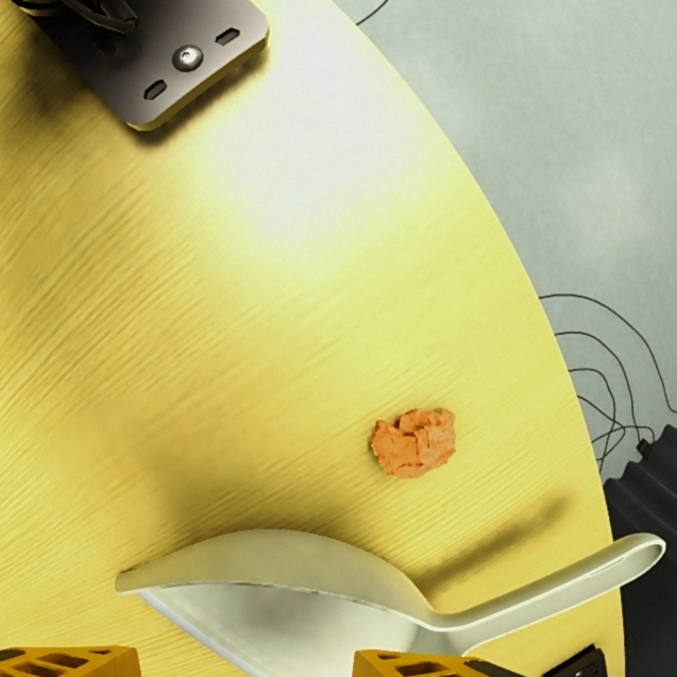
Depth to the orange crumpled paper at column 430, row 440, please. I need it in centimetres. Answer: 17.3 centimetres
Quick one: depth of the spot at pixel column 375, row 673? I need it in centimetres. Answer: 7.6 centimetres
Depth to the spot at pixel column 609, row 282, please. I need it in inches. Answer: 39.9 inches
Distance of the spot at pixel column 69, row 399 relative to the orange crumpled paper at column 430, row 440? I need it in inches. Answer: 6.9 inches
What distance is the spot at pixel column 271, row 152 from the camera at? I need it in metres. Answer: 0.163 metres
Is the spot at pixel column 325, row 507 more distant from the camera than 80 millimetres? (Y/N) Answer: Y
